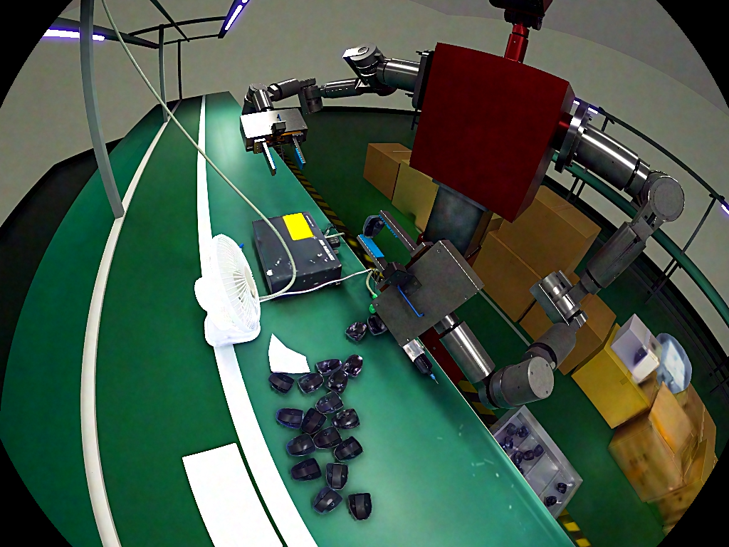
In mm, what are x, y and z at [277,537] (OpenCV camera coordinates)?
(-126, 383, 255)

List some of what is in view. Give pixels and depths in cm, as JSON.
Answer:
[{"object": "white carton", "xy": [643, 352], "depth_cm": 93.8}, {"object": "dark plastic shell", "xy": [281, 415], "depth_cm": 39.6}, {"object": "white desk fan", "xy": [226, 298], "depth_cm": 35.8}]

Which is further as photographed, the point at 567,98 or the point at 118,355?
the point at 118,355

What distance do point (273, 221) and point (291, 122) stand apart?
10.11 inches

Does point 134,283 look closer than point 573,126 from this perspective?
No

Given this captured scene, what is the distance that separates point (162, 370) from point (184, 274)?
0.267m

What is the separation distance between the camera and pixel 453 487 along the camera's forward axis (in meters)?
0.343

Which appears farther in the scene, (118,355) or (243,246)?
(243,246)

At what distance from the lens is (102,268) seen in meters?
0.539

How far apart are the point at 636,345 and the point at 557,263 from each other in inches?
28.60

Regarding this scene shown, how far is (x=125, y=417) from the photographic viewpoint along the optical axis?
321 mm

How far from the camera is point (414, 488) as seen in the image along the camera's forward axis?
342mm

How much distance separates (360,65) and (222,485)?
2.990 ft

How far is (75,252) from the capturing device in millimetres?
558

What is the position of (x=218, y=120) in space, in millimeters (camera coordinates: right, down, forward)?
(-1114, -1163, 1671)

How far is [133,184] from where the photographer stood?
887 millimetres

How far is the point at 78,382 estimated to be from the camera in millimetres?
320

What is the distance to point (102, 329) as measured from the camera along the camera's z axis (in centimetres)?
42.7
